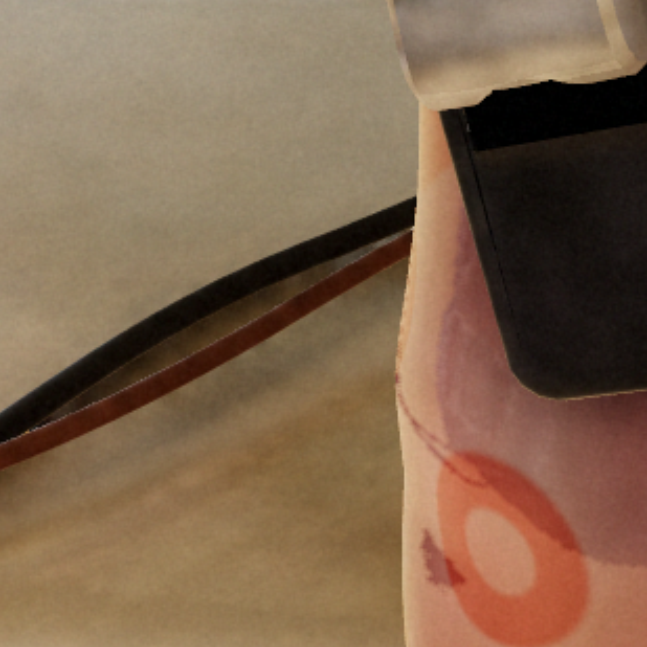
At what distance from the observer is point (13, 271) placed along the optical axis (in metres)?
0.486

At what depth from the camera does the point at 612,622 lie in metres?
0.255

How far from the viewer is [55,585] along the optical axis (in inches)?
15.44

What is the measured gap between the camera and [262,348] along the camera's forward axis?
0.455m

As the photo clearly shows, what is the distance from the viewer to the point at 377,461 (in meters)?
0.420

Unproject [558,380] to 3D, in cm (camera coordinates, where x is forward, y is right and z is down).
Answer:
(23.3, 1.8, 0.4)

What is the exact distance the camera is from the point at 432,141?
25.9cm

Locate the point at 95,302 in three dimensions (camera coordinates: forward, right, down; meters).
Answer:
(0.473, -0.035, -0.003)

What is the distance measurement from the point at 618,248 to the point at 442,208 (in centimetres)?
3.4

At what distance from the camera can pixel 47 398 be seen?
0.433 m

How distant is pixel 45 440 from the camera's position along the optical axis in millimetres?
413
